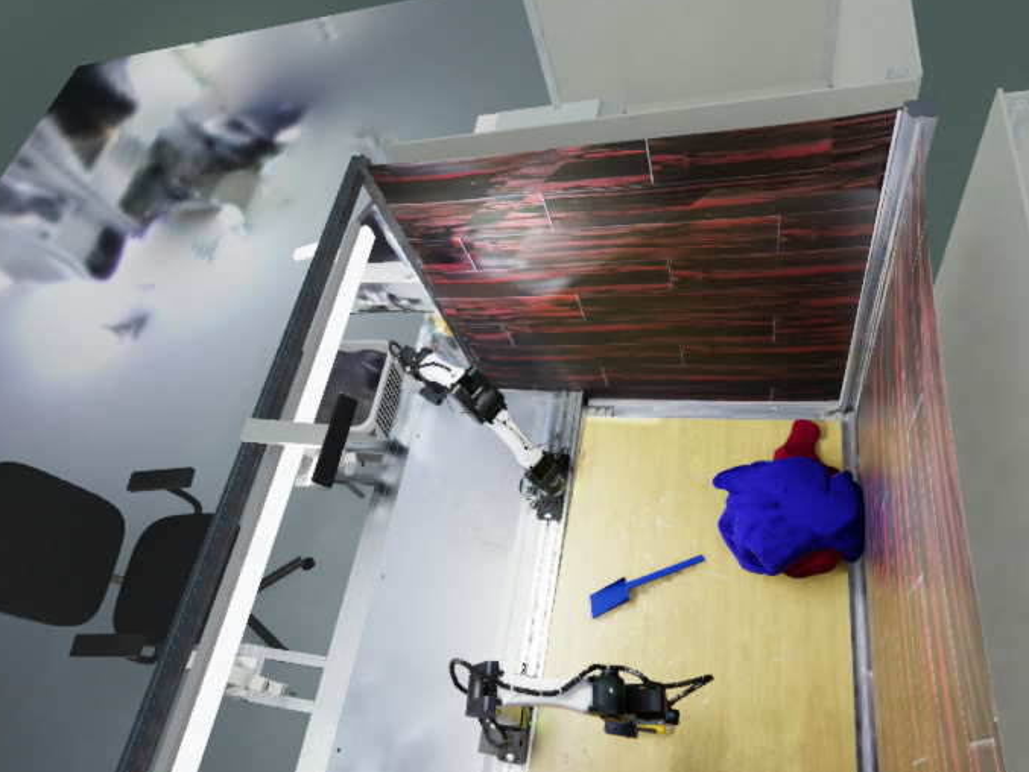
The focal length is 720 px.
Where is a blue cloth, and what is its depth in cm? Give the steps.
Position in the image: (766, 537)
Endpoints: (785, 459), (796, 562)
Span in the image = sqrt((796 - 785)**2 + (562 - 459)**2) = 104 px
True span ~ 26.2 cm
Depth = focal length * true span / span in the image = 720 * 26.2 / 104 = 181.4 cm
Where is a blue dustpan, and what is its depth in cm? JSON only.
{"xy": [611, 599], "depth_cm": 184.0}
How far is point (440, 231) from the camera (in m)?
1.648
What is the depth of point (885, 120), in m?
1.214
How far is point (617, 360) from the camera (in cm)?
199.3
